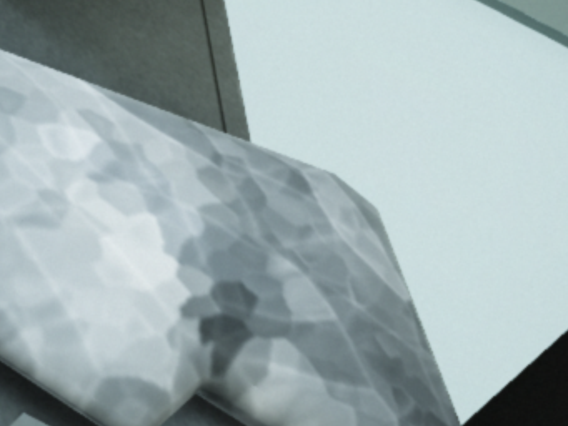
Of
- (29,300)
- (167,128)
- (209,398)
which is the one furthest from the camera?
(167,128)

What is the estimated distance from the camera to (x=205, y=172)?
638mm

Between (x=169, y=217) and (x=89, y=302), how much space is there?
5.5cm

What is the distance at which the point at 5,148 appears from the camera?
0.58m

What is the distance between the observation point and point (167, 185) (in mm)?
618

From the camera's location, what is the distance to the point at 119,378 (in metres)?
0.55

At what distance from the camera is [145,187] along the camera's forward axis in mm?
611

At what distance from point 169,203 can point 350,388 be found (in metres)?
0.07

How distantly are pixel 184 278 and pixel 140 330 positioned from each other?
0.097 feet

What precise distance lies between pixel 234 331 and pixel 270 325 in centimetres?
1.7

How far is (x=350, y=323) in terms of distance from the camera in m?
0.64

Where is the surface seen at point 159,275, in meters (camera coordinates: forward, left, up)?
(0.586, 0.035, -0.017)

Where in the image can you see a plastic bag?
[74, 287]

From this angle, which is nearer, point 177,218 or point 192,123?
point 177,218

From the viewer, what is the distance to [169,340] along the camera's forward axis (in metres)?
0.57

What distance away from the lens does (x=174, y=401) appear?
22.34 inches

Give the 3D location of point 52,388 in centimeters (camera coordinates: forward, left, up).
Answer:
(54.5, 6.0, -4.5)

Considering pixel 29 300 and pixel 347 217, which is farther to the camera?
pixel 347 217
